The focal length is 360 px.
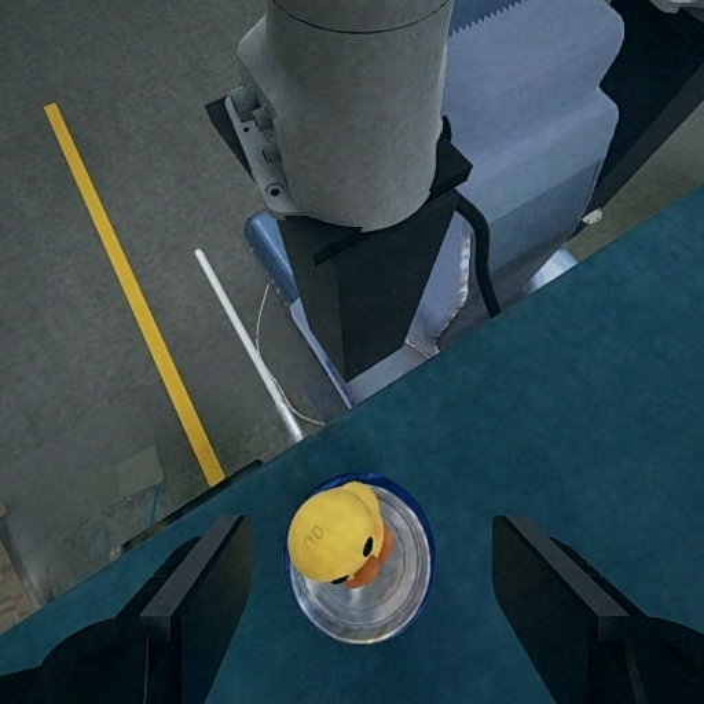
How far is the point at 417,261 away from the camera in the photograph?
1.370 ft

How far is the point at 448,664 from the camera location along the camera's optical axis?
0.227 meters

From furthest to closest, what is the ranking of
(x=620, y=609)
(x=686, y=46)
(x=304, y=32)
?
(x=686, y=46) → (x=304, y=32) → (x=620, y=609)

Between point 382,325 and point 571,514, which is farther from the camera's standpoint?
point 382,325

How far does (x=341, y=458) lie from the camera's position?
26.6 centimetres

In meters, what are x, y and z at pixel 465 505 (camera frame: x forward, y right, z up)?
(0.256, 0.080, -0.108)

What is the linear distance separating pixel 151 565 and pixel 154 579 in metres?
0.222

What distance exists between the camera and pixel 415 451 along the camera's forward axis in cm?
26.8

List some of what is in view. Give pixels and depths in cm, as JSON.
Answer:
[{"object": "yellow duck", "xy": [337, 523], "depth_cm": 11.7}]

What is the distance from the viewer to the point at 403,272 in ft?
1.381

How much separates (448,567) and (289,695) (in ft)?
0.407

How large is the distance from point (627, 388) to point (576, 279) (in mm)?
97

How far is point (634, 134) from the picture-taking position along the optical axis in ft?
1.686

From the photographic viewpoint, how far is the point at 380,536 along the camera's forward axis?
0.128m

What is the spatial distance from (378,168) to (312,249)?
0.264 feet

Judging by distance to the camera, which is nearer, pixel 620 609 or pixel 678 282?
pixel 620 609

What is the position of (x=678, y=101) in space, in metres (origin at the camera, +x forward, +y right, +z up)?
(0.477, 0.428, 0.329)

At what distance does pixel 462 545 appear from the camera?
0.248m
